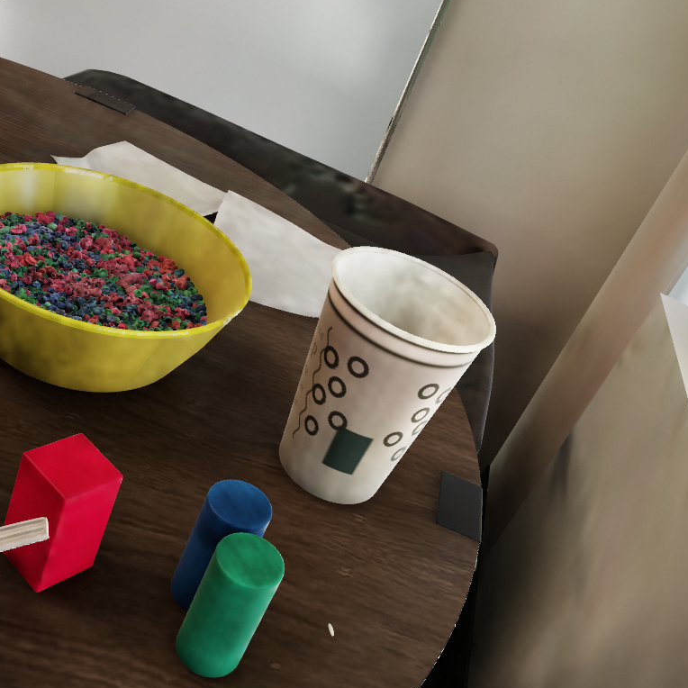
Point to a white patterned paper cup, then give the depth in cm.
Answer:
[349, 446], 46.6 cm

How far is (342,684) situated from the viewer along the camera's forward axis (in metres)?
0.394

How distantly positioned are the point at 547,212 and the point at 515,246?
10.5 cm

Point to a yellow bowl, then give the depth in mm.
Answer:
[60, 358], 448 mm

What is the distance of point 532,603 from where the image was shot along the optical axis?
1531 millimetres

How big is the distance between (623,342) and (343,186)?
24.70 inches

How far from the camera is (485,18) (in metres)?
1.817

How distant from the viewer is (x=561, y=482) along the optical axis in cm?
167.7

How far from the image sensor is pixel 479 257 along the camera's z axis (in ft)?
5.867

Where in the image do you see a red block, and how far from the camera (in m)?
(83, 497), 0.351 m

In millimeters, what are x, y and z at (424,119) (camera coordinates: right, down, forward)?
(174, -485, 1933)

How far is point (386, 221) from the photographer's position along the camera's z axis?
1767mm

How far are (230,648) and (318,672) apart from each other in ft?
0.175

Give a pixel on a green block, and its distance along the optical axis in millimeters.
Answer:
[202, 639], 358 millimeters

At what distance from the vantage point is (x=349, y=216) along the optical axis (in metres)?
1.737

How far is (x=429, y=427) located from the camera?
59.3cm

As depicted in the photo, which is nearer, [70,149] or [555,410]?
[70,149]

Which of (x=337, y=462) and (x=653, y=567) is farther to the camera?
(x=653, y=567)

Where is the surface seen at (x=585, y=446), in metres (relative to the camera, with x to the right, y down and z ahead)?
(0.441, 0.187, 1.634)

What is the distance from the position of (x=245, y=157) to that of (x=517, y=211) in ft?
2.045

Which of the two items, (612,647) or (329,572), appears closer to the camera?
(329,572)
